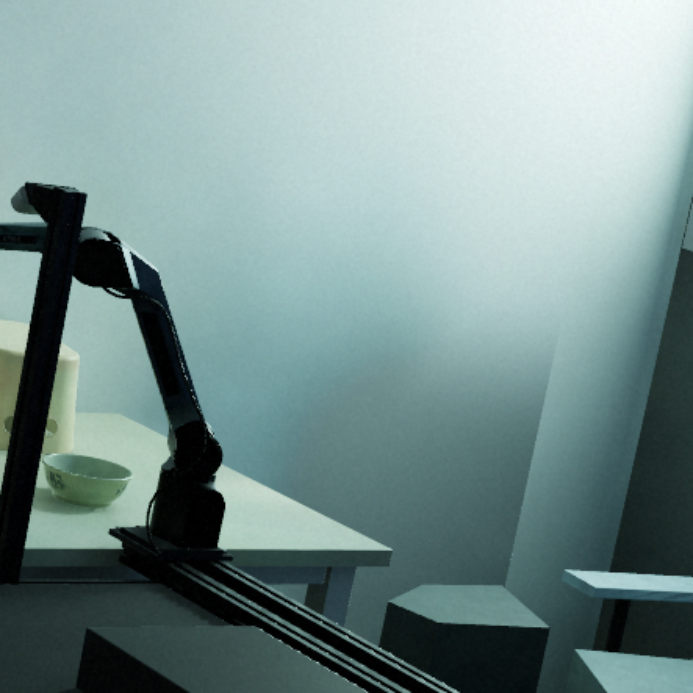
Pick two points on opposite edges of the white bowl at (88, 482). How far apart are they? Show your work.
Actual size: about 11.3 cm
Opposite edges: (43, 472), (124, 489)
Size in pixels = sqrt((124 - 43)^2 + (489 - 472)^2) = 83 px
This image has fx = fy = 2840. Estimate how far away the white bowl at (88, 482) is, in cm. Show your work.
Distance = focal length * actual size / size in pixels = 2840 * 11.3 / 83 = 386.7 cm
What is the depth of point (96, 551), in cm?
367.6
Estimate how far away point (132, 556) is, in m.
3.672
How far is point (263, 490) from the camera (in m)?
4.173
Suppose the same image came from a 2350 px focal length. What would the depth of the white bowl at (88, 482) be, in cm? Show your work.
Distance = focal length * actual size / size in pixels = 2350 * 11.3 / 83 = 319.9 cm
